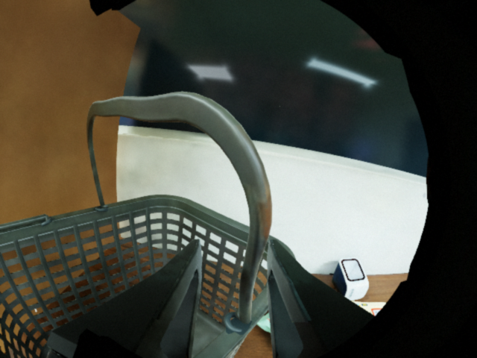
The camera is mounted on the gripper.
wrist view, how much up or down to line the jaws with point x=223, y=140? Measure in m.
Up: 0.05 metres.
wrist view, how much up or down to line the jaws with the grey plastic basket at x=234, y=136? Measure in m.
Up: 0.05 metres.
wrist view, how much up or down to line the jaws with point x=203, y=118? Measure in m.
Up: 0.06 metres.
Q: lateral offset of point x=21, y=165 from the end effector's fingertips. Measure in m.
Left: 0.40 metres.
How far ahead, along the approach direction, is point x=223, y=140 from the gripper fingers? Measure in m.
0.02 metres.
I'm aiming for point x=203, y=118: left or right from here?
Left.
